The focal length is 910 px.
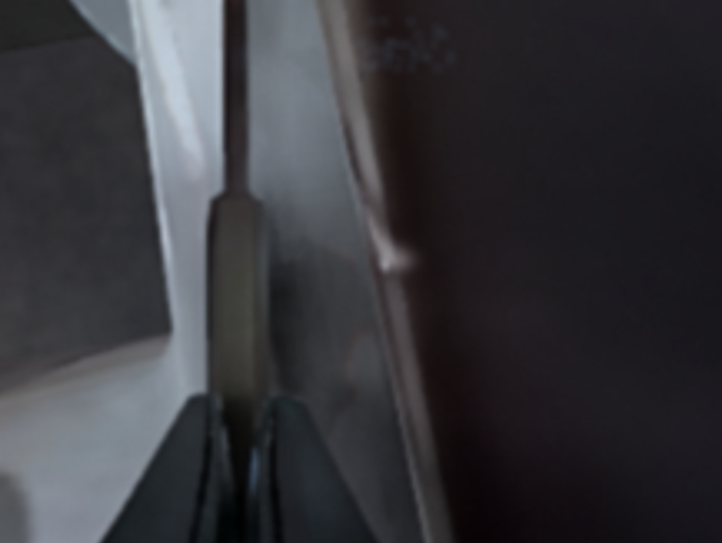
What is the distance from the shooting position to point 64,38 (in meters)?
0.829

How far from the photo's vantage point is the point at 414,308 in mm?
97

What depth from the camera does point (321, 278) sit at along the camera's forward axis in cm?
10.7

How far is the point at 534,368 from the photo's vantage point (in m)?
0.099

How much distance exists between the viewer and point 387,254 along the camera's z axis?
97mm

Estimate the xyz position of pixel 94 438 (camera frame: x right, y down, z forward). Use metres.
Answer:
(-0.038, 0.023, 0.127)

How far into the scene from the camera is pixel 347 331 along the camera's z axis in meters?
0.108

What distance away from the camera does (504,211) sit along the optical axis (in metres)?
0.098

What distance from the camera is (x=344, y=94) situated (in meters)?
0.096

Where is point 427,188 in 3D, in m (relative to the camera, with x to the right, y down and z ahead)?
(0.006, -0.009, 0.096)

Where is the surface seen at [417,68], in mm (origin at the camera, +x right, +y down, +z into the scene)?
(5, -21, 95)

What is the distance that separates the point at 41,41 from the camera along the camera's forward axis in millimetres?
826
